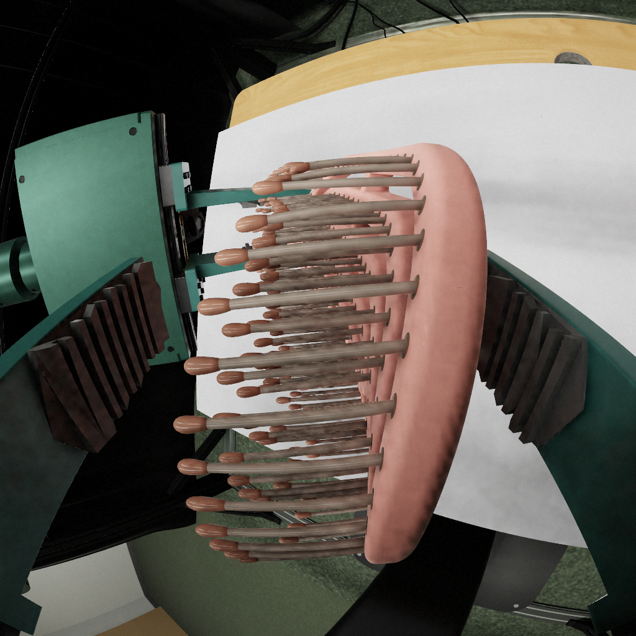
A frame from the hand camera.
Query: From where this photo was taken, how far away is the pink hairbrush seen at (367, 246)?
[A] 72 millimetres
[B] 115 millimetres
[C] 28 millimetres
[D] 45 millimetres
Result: C
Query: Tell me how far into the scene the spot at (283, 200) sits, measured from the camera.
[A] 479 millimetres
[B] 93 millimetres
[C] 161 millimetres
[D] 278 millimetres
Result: B
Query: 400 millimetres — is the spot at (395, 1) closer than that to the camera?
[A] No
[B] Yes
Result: A
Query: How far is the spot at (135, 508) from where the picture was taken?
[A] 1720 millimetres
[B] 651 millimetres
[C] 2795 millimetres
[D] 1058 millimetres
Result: D
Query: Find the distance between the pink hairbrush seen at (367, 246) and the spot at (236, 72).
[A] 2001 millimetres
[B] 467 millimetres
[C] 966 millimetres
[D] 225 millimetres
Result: A
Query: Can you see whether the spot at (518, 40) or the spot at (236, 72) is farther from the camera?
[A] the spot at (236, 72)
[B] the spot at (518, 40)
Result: A
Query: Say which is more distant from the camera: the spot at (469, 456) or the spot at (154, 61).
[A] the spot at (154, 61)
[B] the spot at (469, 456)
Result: A
